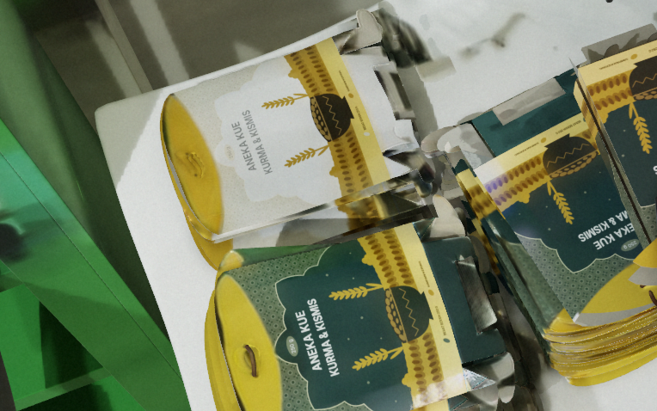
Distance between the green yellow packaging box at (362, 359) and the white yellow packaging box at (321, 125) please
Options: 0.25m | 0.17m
0.25m
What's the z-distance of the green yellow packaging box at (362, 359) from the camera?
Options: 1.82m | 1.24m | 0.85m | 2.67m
1.24m
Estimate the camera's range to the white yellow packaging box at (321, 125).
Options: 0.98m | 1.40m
1.40m
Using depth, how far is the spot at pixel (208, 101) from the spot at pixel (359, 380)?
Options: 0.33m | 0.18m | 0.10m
0.33m
